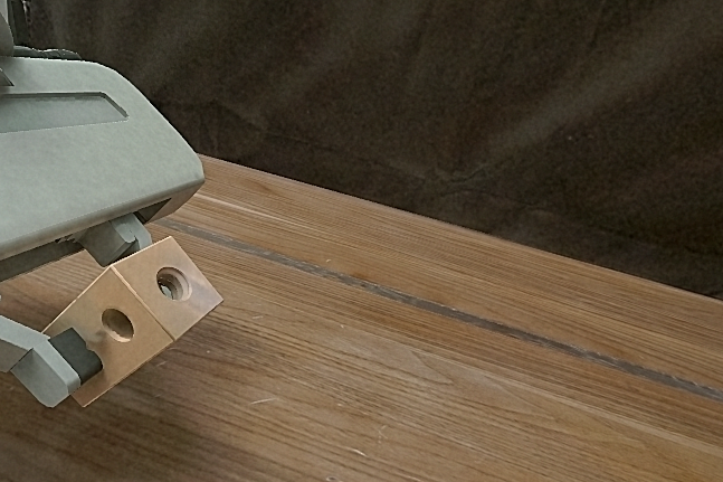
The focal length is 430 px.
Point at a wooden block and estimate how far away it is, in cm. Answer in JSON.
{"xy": [136, 309], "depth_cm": 13.3}
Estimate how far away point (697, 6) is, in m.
0.483
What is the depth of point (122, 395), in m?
0.243
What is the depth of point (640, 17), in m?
0.499
